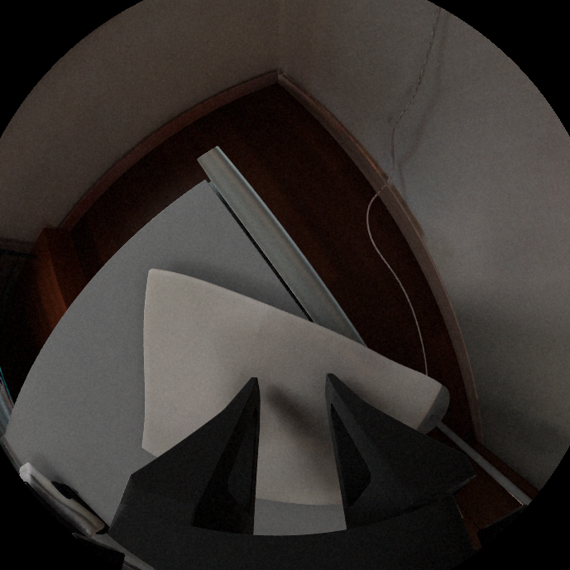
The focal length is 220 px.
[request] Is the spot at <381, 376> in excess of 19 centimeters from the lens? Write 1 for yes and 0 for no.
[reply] 0
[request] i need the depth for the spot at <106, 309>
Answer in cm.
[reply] That's 12.9 centimeters.
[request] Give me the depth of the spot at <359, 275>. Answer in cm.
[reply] I'd estimate 87.2 centimeters.
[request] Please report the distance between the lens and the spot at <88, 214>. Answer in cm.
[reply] About 82.7 centimeters.
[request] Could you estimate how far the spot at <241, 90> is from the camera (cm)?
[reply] About 79.9 centimeters from the camera.
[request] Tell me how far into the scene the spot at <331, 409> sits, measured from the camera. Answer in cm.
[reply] Somewhere near 8.7 centimeters.
